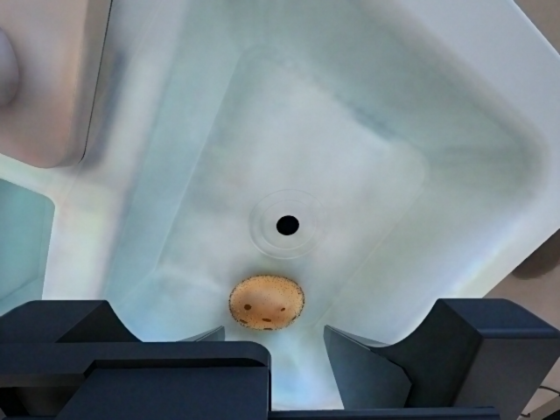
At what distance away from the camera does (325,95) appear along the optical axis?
0.393ft

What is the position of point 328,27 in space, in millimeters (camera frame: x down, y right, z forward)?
(-73, 19, 76)

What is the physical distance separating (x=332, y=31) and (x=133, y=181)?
0.326 ft

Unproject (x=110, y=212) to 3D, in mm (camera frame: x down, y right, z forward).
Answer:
(1, -70, 79)

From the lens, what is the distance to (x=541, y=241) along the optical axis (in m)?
0.099

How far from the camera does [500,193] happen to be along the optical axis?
0.101m

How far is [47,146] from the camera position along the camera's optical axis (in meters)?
0.062

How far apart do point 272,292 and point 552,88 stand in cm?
16.5

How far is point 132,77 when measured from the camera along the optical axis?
0.206 feet

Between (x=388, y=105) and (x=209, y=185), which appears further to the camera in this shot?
(x=209, y=185)

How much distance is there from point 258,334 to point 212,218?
0.111 metres

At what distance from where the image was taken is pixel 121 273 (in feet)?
0.338

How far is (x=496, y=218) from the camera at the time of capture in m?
0.100

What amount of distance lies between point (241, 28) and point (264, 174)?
7.6cm

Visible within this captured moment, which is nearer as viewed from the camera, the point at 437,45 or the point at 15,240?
the point at 437,45

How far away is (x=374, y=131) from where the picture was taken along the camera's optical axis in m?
0.130

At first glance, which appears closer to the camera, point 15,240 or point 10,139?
point 10,139

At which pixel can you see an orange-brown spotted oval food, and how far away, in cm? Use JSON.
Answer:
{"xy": [269, 299], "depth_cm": 13.6}
